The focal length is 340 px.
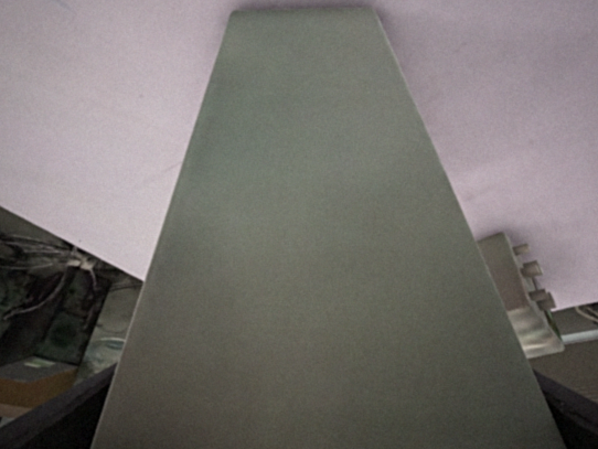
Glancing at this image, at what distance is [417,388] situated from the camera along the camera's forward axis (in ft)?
0.20

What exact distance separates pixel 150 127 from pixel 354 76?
167 mm

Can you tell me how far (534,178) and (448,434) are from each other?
28.4 centimetres

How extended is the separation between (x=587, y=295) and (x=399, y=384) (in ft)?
1.72

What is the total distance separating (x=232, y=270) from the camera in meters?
0.08

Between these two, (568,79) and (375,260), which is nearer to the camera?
(375,260)

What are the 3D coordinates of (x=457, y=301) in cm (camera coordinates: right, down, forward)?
(3.4, 1.7, 7.2)

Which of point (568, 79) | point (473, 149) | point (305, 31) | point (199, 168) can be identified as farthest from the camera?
point (473, 149)

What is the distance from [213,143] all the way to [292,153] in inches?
1.03

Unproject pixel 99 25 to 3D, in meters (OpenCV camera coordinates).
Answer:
(-0.109, -0.109, 0.192)

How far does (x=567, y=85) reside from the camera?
20.9cm

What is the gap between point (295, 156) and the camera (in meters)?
0.10

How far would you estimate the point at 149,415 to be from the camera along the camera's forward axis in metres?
0.06

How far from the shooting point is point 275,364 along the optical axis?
66 mm

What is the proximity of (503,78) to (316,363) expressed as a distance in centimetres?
22.3

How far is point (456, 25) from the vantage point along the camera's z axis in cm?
18.4

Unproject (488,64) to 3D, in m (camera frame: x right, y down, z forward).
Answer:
(0.115, -0.098, 0.200)

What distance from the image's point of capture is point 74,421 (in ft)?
0.22

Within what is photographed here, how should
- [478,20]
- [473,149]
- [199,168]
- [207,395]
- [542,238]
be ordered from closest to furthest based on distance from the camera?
[207,395]
[199,168]
[478,20]
[473,149]
[542,238]

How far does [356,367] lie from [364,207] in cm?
4.1

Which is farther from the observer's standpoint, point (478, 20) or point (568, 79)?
point (568, 79)

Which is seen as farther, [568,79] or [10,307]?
[10,307]

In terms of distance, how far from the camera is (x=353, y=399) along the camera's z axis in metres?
0.06
